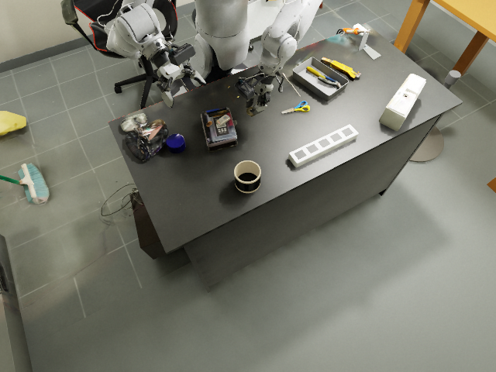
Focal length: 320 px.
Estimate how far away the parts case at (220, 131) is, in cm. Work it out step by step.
True span ~ 13.5 cm
Endpoints: (217, 115), (224, 149)
Span in the image = sqrt((224 - 217)**2 + (149 - 115)**2) = 35 px
Depth = focal length * true span / span in the image = 320 * 13.5 / 35 = 123.4 cm
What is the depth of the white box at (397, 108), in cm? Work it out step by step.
True span ~ 24.4 cm
Endpoints: (387, 127), (416, 75)
Span in the image = sqrt((416 - 387)**2 + (127 - 75)**2) = 60 px
Depth = focal length * true span / span in the image = 320 * 24.4 / 60 = 130.1 cm
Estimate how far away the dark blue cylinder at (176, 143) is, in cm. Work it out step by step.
True span ~ 7.2 cm
Endpoints: (165, 143), (185, 143)
Span in the image = 185 - 165 = 20 px
Depth = focal length * true span / span in the image = 320 * 7.2 / 20 = 115.2 cm
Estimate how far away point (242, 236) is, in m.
1.314
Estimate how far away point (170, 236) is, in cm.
103.7
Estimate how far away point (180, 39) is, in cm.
278.5
